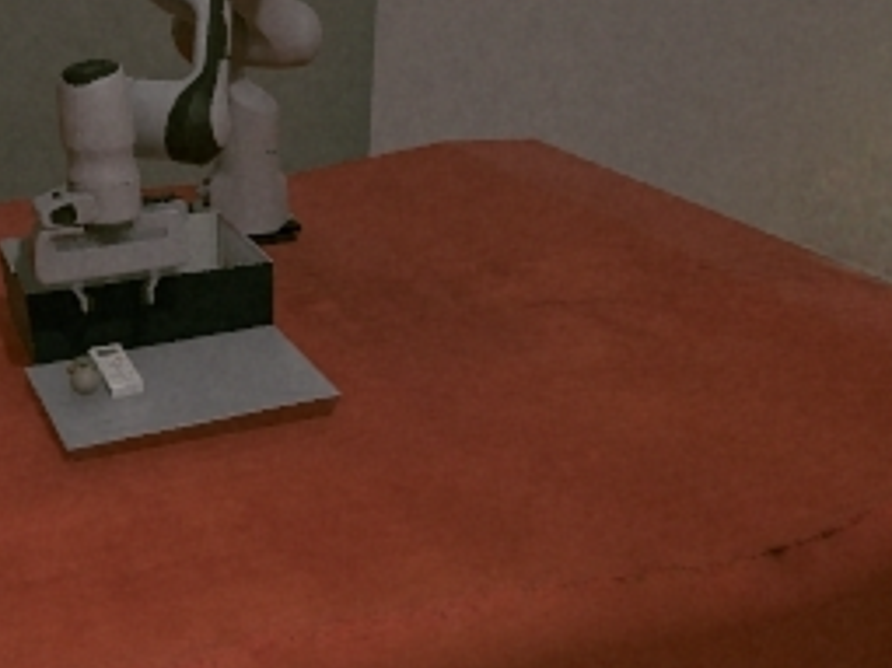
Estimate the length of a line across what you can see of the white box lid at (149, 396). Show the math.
Physical size ~ 34.8 cm
Opposite edges: (49, 415), (313, 367)
Apparent size = sqrt((313 - 49)**2 + (415 - 367)**2) = 268 px
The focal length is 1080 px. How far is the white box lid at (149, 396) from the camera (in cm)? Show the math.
Distance = focal length * physical size / apparent size = 1080 * 34.8 / 268 = 140.2 cm
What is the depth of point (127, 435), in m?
1.29
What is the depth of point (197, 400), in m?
1.36
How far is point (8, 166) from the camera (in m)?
3.03
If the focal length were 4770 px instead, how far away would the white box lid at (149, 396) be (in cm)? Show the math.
Distance = focal length * physical size / apparent size = 4770 * 34.8 / 268 = 619.4 cm
